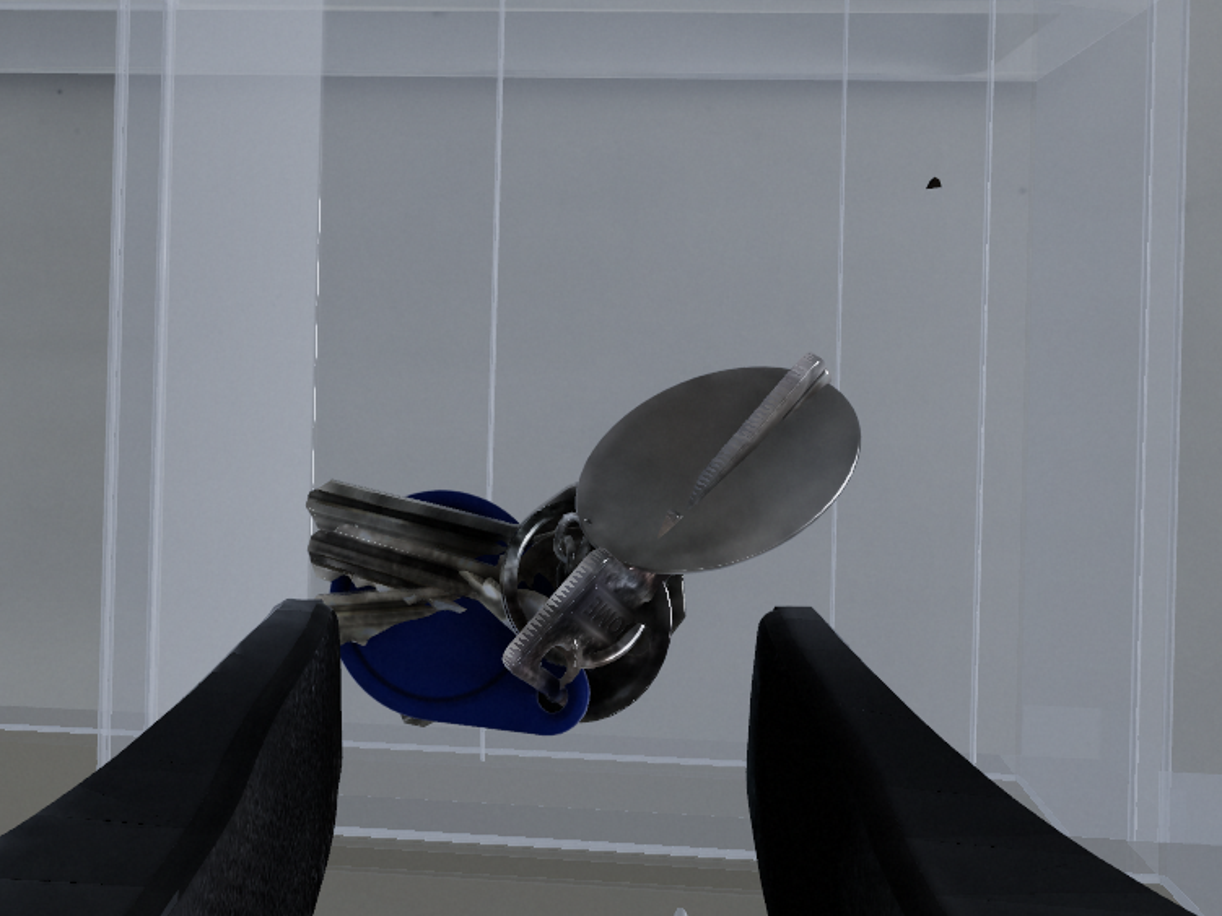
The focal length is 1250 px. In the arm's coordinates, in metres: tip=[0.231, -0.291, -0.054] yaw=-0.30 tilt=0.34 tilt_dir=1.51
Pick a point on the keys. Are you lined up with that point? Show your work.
Keys: at (467, 599)
Spot straight below the gripper: (570, 601)
Gap right in the image ≈ -0.016 m
Gap up in the image ≈ -0.004 m
Image right, in the arm's axes = (cos(yaw), sin(yaw)) = (cos(-0.30), sin(-0.30)) = (0.955, -0.296)
Image up, in the arm's axes = (-sin(yaw), cos(yaw)) = (0.296, 0.955)
Move = gap right × image right + gap up × image up = -0.016 × (0.955, -0.296) + (-0.004) × (0.296, 0.955) = (-0.016, 0.001) m
New position = tip + move = (0.231, -0.291) + (-0.016, 0.001) = (0.215, -0.290) m
Length of the move = √((-0.016)² + 0.001²) = 0.016 m
Lined up (within 0.02 m)? 0.016 < 0.02, so yes
